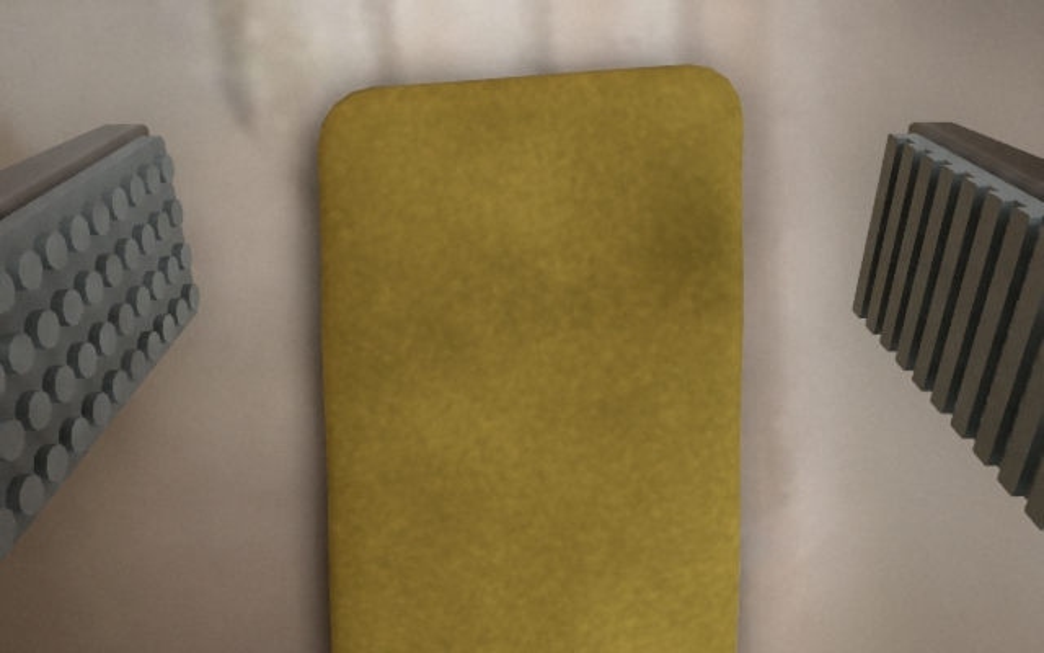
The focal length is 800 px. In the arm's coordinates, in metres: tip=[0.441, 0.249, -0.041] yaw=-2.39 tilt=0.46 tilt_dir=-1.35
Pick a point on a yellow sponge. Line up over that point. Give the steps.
Yellow sponge: pixel (545, 314)
Spot straight below the gripper: (489, 208)
Gap right in the picture ≈ 0.008 m
Gap up in the picture ≈ -0.016 m
Picture right, in the arm's axes = (cos(yaw), sin(yaw)) = (cos(-2.39), sin(-2.39)) = (-0.731, -0.683)
Picture up, in the arm's axes = (-sin(yaw), cos(yaw)) = (0.683, -0.731)
Move = gap right · picture right + gap up · picture up = 0.008 · (-0.731, -0.683) + (-0.016) · (0.683, -0.731) = (-0.017, 0.006) m
New position = tip + move = (0.441, 0.249) + (-0.017, 0.006) = (0.424, 0.255) m
Distance to move = √((-0.017)² + 0.006²) = 0.018 m
Lined up to begin with (within 0.02 m)? 0.018 < 0.02, so yes
